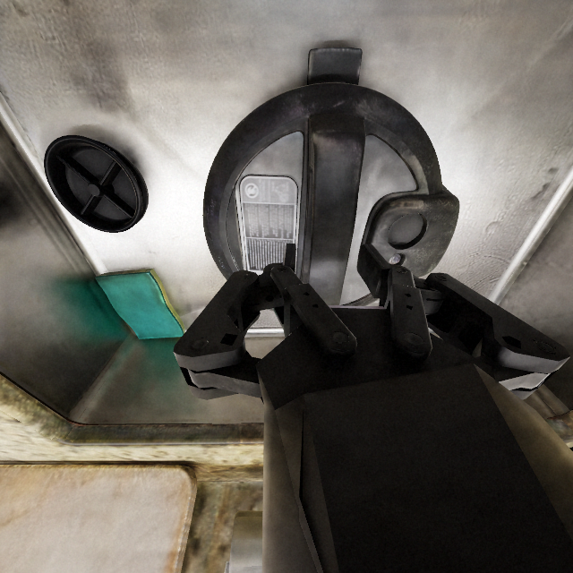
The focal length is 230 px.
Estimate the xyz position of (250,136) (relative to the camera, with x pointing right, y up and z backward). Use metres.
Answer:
(-0.026, 0.109, -0.164)

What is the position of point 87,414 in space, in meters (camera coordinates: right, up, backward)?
(-0.228, -0.147, -0.258)

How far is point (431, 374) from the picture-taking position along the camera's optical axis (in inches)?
1.84

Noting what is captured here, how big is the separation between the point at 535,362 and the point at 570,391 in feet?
0.85

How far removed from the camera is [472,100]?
7.35 inches

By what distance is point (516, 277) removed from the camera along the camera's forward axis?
0.28 metres

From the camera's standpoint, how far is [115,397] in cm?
27.5

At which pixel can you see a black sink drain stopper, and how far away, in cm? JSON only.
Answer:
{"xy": [81, 186], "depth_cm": 21.9}

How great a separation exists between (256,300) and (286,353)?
4.8 centimetres

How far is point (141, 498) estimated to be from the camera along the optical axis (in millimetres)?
236

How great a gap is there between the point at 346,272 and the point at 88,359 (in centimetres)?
31.9

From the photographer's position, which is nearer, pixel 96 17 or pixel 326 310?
pixel 326 310

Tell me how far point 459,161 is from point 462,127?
28 mm

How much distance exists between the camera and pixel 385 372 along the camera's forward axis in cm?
7.3

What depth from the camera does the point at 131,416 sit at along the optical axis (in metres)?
0.26

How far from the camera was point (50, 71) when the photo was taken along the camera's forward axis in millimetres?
176

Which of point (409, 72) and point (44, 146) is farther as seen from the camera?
point (44, 146)

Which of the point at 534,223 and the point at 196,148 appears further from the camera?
the point at 534,223
